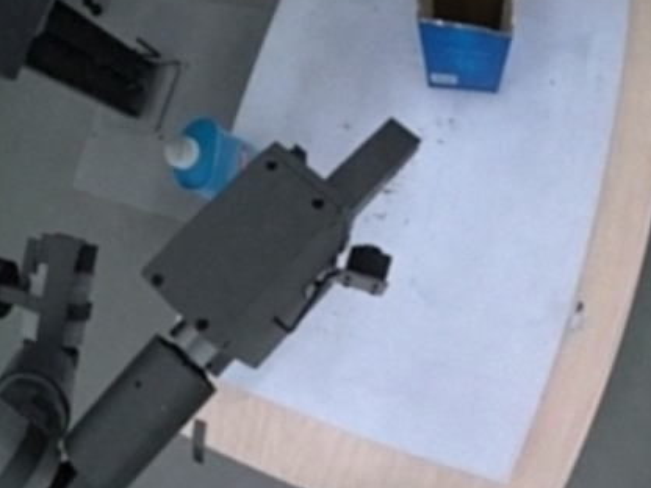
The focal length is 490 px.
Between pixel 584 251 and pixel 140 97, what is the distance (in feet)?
3.211

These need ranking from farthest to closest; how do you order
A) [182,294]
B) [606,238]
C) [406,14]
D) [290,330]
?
[406,14] > [606,238] > [290,330] > [182,294]

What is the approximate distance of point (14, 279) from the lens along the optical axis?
46.3 centimetres

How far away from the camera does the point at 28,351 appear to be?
1.132 ft

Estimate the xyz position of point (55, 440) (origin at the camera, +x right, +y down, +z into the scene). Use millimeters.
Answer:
(-189, 134, 283)

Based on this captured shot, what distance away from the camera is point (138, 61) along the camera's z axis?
1.006m

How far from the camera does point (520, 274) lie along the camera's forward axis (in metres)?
0.557

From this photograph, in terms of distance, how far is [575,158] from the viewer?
21.62 inches

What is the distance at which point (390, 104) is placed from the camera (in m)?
0.614

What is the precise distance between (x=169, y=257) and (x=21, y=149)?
6.220 ft

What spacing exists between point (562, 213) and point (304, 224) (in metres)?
0.462

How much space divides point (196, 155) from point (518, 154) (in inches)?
15.09

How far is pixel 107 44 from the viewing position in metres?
0.908

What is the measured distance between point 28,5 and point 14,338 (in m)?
1.559

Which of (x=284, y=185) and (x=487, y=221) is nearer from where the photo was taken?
(x=284, y=185)

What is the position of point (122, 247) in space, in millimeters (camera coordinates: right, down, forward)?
(-653, 8, 1475)

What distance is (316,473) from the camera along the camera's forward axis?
24.01 inches

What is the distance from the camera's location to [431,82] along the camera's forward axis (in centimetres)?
58.4

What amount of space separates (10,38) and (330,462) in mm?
668

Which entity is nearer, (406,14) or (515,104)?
(515,104)

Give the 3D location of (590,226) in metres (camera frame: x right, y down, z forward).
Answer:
(0.327, -0.025, 0.539)

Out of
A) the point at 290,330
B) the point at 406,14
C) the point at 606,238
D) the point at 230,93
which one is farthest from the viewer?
the point at 230,93
